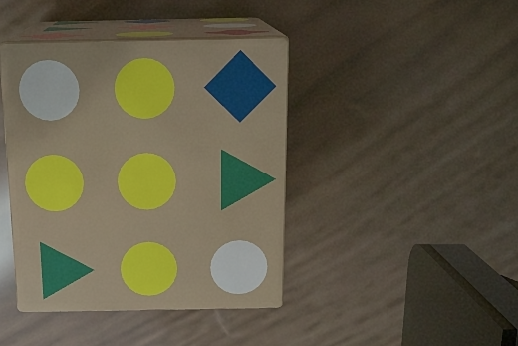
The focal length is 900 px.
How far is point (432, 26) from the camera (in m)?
0.227
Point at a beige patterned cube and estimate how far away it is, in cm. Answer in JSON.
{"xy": [111, 195], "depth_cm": 18.3}
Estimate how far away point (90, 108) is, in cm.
17.7
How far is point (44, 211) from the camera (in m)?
0.184
